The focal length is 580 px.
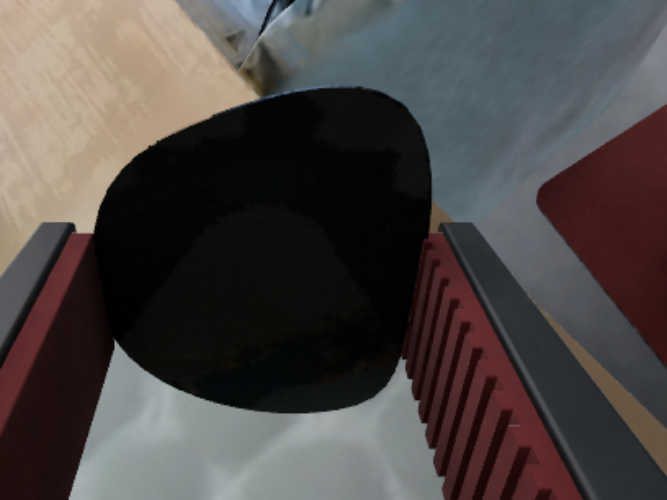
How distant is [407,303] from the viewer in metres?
0.084

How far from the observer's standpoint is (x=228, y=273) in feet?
0.250

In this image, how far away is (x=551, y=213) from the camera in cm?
94.6

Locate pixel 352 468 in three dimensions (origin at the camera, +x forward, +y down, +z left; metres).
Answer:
(0.212, 0.079, -0.006)

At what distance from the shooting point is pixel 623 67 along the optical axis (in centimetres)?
78.1

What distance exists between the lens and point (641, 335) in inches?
35.33

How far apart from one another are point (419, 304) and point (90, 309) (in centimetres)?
4.4

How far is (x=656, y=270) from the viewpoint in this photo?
2.947ft

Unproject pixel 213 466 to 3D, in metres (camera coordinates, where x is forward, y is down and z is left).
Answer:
(0.227, 0.087, 0.049)

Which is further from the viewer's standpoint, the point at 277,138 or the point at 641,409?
the point at 641,409

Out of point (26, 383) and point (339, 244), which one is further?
point (339, 244)

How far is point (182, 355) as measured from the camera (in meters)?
0.085

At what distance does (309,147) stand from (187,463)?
0.198 meters

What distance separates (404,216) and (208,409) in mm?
181

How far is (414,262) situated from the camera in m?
0.080

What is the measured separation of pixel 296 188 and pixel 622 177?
3.156ft

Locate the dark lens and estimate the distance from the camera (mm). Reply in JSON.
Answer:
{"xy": [255, 281], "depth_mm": 77}

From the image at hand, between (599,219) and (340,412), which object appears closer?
(340,412)
